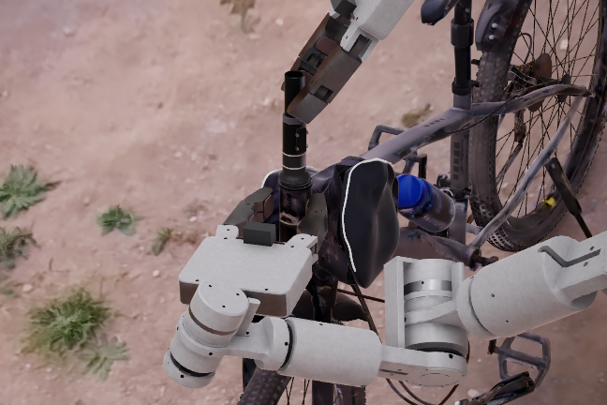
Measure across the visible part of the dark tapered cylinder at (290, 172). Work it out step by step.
Physical span ~ 4.3 cm
Edges: (279, 172), (308, 173)
Span in the image = sqrt((308 - 279)**2 + (173 - 172)**2) = 29 px
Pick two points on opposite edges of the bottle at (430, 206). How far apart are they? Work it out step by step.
Physical span ~ 7.0 cm
Edges: (419, 225), (441, 190)
Span in the image = sqrt((441 - 419)**2 + (225 - 190)**2) = 41 px
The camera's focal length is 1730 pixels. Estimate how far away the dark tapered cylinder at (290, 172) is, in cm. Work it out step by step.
Depth = focal length * physical span / span in the image = 1730 * 4.3 / 29 = 256.5 cm
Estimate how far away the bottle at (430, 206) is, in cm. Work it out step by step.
Depth = focal length * physical span / span in the image = 1730 * 7.0 / 41 = 295.4 cm
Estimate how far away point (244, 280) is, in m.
2.278
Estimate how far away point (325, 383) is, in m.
2.598
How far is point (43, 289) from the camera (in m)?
3.744
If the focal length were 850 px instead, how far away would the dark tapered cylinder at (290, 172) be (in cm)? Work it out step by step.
Depth = focal length * physical span / span in the image = 850 * 4.3 / 29 = 126.0 cm
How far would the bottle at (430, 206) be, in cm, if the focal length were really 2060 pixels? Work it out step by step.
Depth = focal length * physical span / span in the image = 2060 * 7.0 / 41 = 351.7 cm
